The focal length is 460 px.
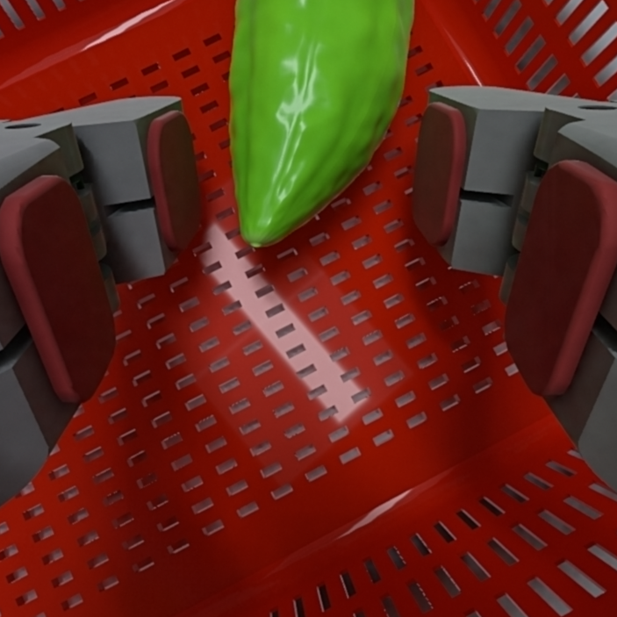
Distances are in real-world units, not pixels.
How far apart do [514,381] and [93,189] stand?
5.07 inches

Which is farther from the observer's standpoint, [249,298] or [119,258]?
[249,298]

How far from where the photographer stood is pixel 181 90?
0.535 feet

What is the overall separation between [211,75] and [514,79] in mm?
100

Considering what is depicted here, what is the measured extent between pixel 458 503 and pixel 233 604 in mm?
72

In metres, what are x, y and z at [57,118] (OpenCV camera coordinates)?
(-0.054, -0.041, 0.102)

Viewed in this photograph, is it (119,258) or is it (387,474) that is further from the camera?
(387,474)

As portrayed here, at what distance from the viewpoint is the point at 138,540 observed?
13.8 centimetres

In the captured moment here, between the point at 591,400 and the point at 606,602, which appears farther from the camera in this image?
the point at 606,602

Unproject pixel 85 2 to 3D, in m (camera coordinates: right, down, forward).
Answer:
(-0.074, -0.100, 0.159)

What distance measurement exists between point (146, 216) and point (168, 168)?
0.012m

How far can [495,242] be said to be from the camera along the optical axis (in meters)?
0.106

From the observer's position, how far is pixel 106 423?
0.140 metres

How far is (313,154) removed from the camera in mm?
114

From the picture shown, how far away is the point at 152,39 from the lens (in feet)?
0.547

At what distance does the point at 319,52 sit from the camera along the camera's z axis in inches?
4.46

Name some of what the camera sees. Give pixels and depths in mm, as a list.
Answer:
- red plastic basket [311,527]: 135 mm

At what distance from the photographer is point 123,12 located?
16.6 centimetres
